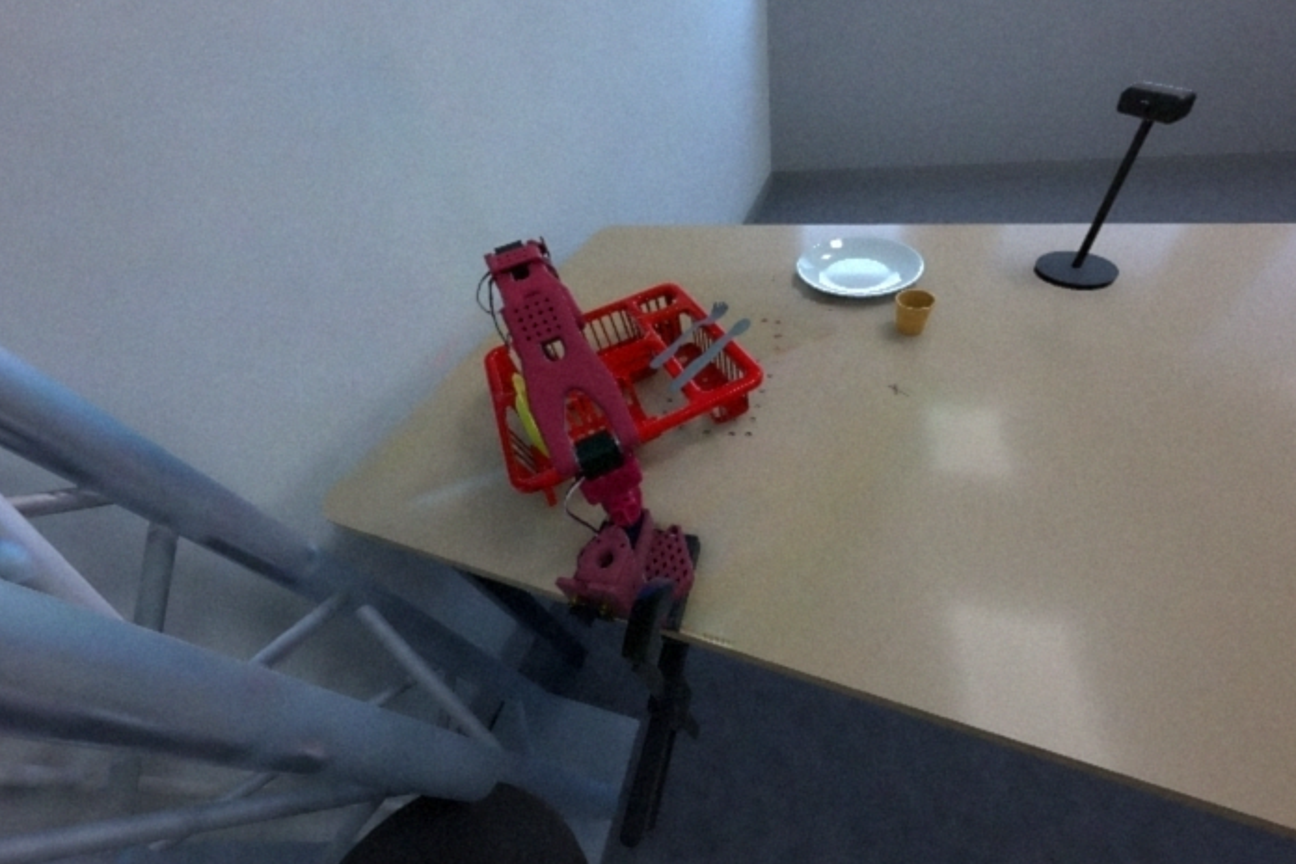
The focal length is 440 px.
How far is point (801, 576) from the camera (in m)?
0.395
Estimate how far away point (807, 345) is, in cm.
62.5
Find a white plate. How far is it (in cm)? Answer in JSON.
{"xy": [855, 259], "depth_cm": 76.9}
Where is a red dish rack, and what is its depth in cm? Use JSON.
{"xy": [719, 391], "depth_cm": 48.6}
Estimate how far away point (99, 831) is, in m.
0.337
